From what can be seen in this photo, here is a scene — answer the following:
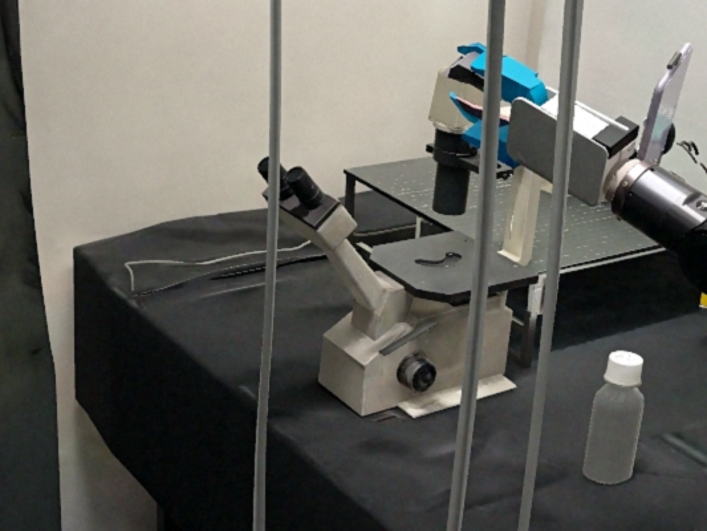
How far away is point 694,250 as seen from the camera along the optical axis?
937 millimetres

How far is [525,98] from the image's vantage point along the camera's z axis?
101.8 cm

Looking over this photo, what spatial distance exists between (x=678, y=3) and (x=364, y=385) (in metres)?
0.758

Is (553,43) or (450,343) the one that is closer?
(450,343)

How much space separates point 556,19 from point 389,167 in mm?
385

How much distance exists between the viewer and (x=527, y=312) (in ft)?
5.340

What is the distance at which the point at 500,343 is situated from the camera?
1599mm

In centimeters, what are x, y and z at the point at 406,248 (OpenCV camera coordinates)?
(7.4, -2.3, 158.0)

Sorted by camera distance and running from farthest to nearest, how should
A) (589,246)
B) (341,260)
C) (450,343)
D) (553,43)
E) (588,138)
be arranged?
(553,43)
(589,246)
(450,343)
(341,260)
(588,138)

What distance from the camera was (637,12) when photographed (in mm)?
1750

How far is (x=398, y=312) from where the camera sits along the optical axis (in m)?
1.491

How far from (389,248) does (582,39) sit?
0.529 metres

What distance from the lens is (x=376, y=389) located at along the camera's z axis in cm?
148.7

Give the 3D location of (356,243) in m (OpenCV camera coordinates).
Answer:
(0.005, -0.039, 2.042)

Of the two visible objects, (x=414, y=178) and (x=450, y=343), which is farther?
(x=414, y=178)

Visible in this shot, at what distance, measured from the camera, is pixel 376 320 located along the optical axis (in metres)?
1.479

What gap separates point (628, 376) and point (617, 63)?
653 mm
